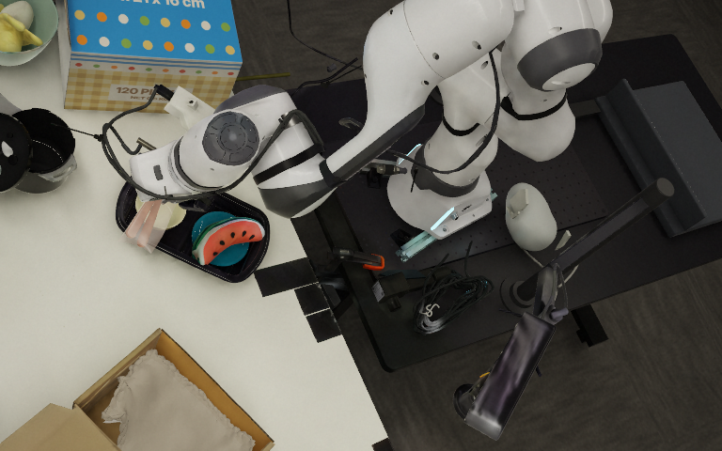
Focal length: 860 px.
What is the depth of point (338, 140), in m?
1.708
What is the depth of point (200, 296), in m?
1.413
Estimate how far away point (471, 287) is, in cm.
164.7
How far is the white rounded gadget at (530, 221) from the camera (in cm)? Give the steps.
Real size ≈ 13.9 cm
Edge pixels: (512, 186), (544, 248)
Size in the image = √((544 - 512)² + (248 - 186)²) = 70 px
Distance = focal length × real size / size in the image = 860 × 13.9 / 70 = 170.8 cm
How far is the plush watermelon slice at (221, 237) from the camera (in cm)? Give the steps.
Real size ≈ 12.4 cm
Edge pixels: (191, 252), (258, 221)
Size in the image = √((258 - 191)² + (252 - 221)²) = 74 px
Distance = focal length × real size / size in the image = 860 × 12.4 / 74 = 144.1 cm
